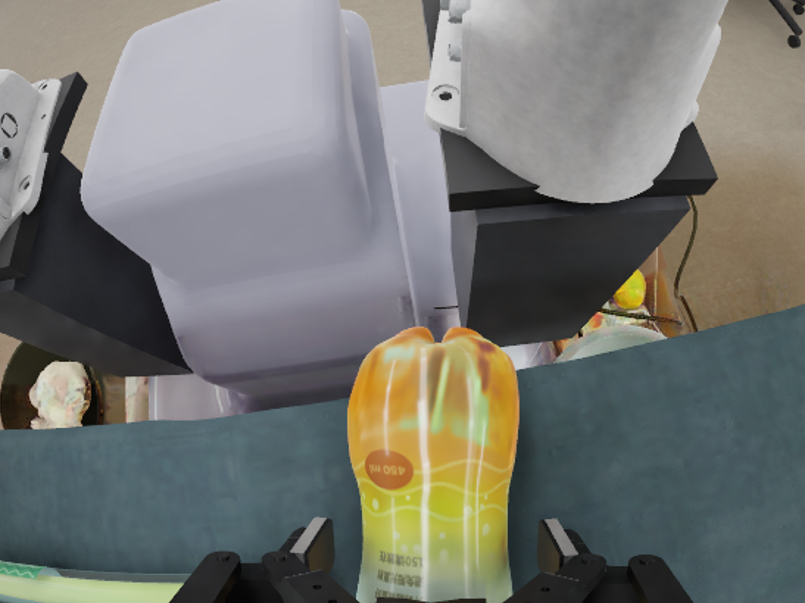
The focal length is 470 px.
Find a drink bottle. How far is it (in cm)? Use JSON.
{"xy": [420, 408], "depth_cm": 15.9}
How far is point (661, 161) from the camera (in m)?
0.244
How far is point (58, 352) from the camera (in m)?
0.421
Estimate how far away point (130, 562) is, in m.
0.193
